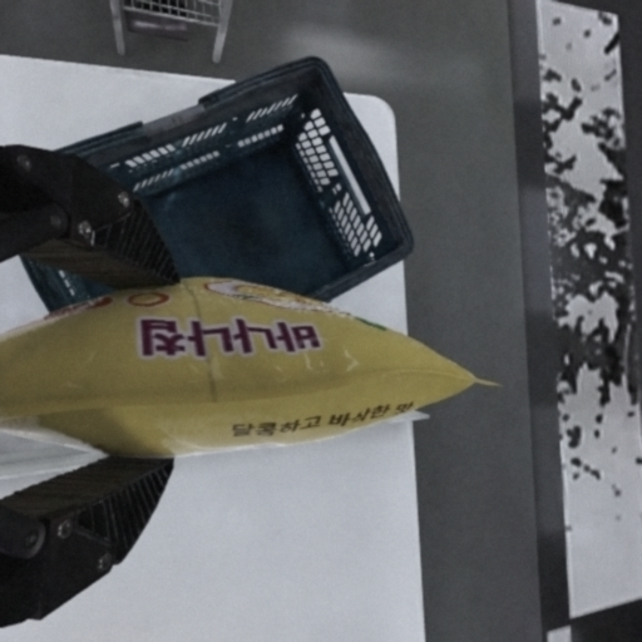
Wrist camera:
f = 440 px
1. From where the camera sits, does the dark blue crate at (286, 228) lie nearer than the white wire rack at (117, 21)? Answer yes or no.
yes
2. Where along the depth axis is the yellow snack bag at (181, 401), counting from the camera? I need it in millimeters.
120
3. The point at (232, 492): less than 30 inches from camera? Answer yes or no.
yes
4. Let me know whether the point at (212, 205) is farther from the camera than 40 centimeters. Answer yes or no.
yes
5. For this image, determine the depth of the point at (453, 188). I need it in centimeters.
149.9
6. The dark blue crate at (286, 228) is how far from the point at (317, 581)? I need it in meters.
0.435
